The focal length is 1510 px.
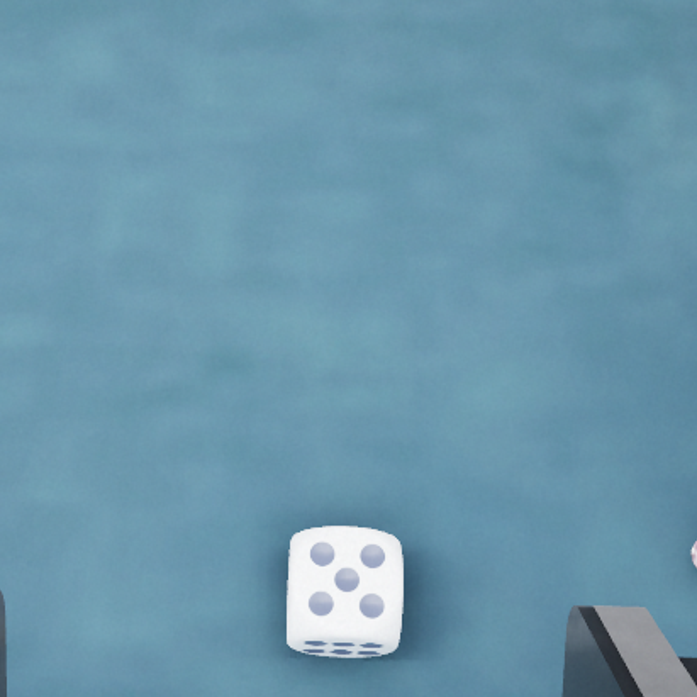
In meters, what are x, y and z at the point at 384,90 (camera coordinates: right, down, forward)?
(0.007, -0.048, 0.284)

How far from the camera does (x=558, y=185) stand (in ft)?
0.914

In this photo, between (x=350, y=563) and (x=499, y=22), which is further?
(x=499, y=22)

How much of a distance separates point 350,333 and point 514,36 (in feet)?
0.229

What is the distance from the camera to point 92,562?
9.71 inches

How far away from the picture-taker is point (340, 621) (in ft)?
0.746

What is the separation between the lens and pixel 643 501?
257 millimetres

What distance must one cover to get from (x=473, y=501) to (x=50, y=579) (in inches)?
2.81

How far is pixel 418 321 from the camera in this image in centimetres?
26.7

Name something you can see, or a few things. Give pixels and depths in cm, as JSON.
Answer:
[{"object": "white die", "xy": [346, 575], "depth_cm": 23.0}]

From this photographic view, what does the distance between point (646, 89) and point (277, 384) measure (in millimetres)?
92

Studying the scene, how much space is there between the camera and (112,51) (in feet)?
0.931

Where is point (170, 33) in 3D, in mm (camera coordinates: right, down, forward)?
(-34, -60, 286)

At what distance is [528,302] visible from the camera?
26.9cm

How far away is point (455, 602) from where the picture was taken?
248 mm

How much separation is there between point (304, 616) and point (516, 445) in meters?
0.053

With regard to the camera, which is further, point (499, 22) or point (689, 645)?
point (499, 22)

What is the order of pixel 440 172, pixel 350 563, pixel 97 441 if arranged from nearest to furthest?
1. pixel 350 563
2. pixel 97 441
3. pixel 440 172
